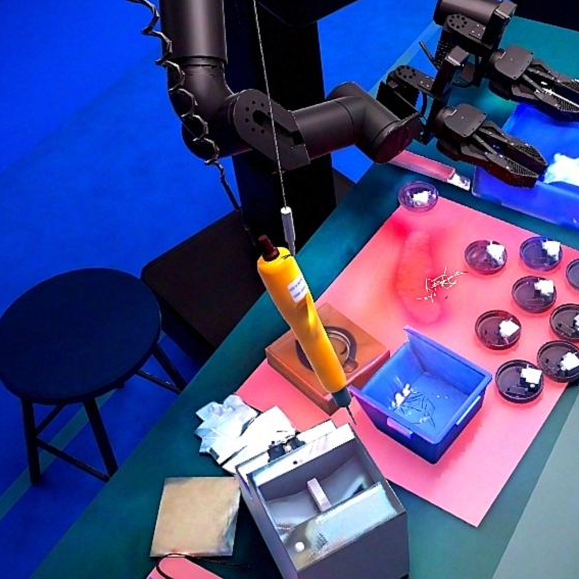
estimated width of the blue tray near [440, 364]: 0.132 meters
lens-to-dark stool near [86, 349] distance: 1.778 meters
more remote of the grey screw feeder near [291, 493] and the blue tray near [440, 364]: the blue tray
